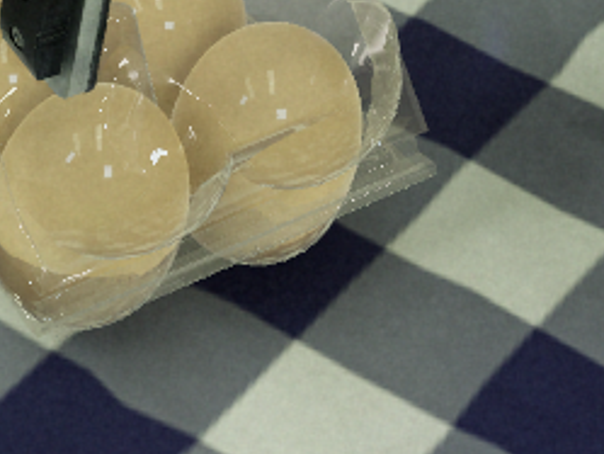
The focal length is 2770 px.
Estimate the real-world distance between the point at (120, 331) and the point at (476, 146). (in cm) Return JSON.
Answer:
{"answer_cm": 11.4}
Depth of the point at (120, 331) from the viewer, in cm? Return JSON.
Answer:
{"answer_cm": 65.0}
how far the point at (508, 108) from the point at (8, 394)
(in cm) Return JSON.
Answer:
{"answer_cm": 16.5}
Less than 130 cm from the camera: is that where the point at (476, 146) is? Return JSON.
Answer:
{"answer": true}
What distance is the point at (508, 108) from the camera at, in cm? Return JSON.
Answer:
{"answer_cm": 72.0}
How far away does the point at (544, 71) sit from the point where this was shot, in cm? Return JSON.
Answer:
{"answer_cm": 73.3}
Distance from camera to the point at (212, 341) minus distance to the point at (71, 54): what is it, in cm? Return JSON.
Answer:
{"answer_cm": 8.9}
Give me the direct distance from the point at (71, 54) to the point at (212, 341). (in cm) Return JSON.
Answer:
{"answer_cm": 11.1}
